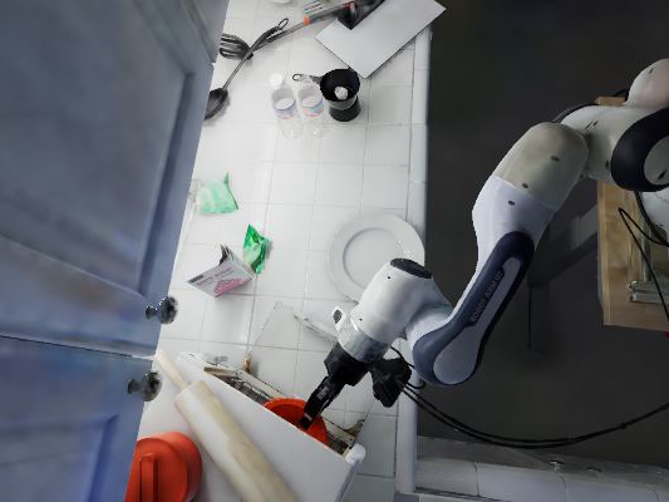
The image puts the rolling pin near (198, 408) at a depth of 0.686 meters.
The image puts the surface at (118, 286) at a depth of 0.412 meters.
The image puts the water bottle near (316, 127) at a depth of 1.053 meters.
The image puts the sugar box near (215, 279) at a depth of 0.911 meters.
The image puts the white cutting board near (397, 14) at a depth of 1.183 meters.
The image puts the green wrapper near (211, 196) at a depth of 1.066 meters.
